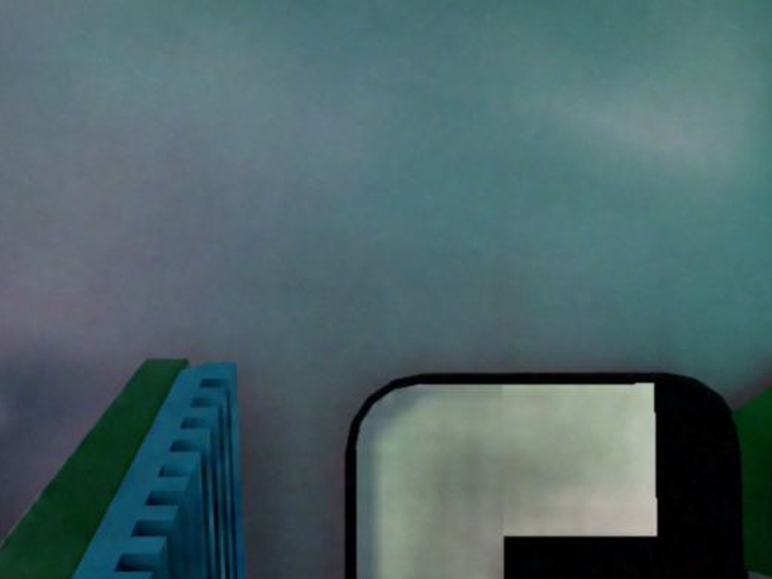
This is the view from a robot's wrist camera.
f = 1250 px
> In the approach direction, what's the distance between the fingertips and the spot at pixel (x=598, y=430)? Round it.
4 cm
> Within 5 cm, is the end effector aimed at the spot at pixel (x=684, y=529)? Return a boolean.
true
> How far forward is the spot at pixel (x=684, y=529), measured from the fingertips along where the gripper points? Round it.
3 cm
